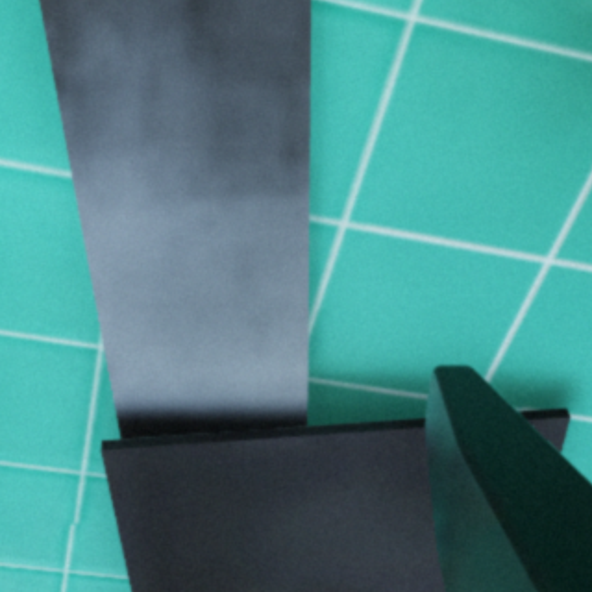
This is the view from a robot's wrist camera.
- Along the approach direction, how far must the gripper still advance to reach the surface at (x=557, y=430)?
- 14 millimetres
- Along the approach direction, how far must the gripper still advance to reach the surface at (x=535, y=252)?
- 17 millimetres
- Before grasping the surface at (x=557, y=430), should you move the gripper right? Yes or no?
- yes
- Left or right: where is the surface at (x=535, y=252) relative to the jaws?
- right
